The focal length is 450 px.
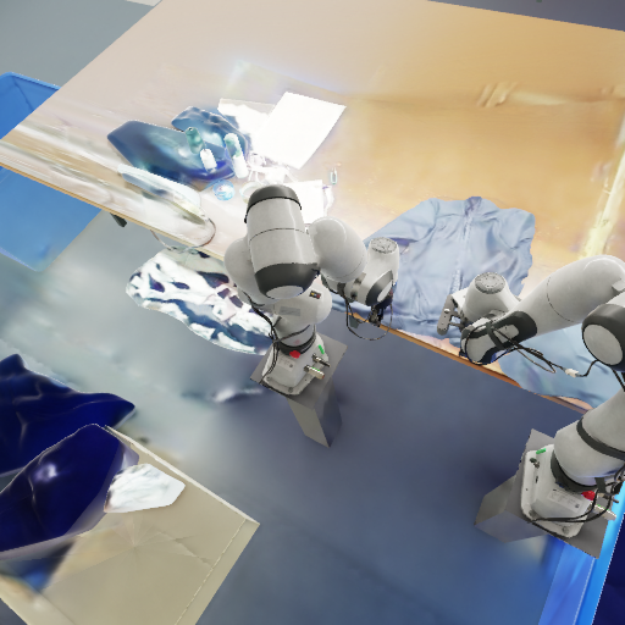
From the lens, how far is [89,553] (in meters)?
1.993

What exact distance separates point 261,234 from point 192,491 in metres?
1.645

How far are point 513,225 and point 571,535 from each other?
987mm

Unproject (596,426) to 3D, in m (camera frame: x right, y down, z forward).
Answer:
(0.532, 0.214, 0.851)

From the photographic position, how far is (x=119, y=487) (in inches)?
75.67

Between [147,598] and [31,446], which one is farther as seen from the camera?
[31,446]

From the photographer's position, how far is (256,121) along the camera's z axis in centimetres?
205.7

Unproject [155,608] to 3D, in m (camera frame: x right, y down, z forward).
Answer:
(-0.643, 1.213, 1.859)

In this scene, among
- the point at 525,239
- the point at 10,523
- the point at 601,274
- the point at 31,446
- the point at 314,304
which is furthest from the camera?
the point at 31,446

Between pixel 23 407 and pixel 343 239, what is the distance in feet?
6.657

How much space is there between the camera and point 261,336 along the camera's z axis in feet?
6.003

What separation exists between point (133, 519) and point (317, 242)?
179.4 centimetres

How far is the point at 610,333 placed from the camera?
667 millimetres

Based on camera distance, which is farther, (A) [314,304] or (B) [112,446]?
(B) [112,446]

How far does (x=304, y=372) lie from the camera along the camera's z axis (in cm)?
139.2

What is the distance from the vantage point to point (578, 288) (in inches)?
30.27

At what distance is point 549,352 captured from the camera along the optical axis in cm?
133.2
